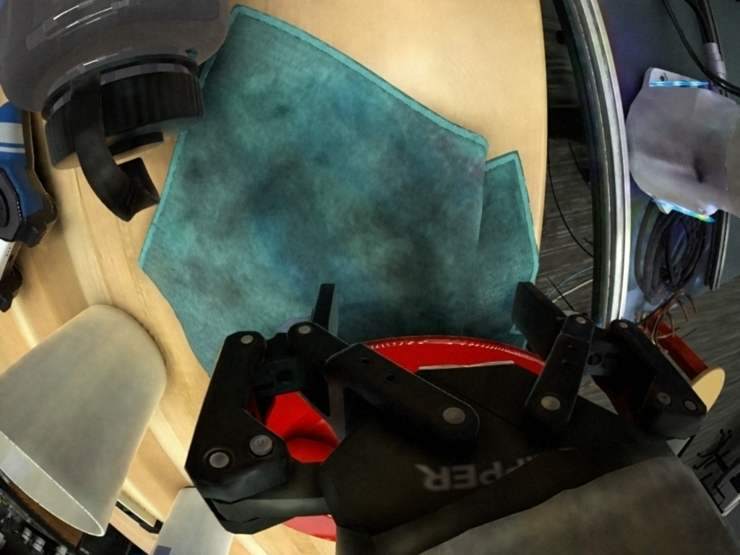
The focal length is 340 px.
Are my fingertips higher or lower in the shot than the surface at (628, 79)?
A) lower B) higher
A

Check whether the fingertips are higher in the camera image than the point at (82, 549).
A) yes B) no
A

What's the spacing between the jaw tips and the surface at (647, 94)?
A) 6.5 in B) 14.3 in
B

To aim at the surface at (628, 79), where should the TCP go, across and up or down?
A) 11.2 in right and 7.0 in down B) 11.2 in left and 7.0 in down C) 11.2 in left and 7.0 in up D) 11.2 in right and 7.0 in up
D

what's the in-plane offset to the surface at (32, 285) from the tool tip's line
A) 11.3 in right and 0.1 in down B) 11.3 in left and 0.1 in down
B

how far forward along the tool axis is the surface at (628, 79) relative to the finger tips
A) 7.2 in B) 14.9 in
A

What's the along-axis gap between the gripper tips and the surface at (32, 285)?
0.4 in.

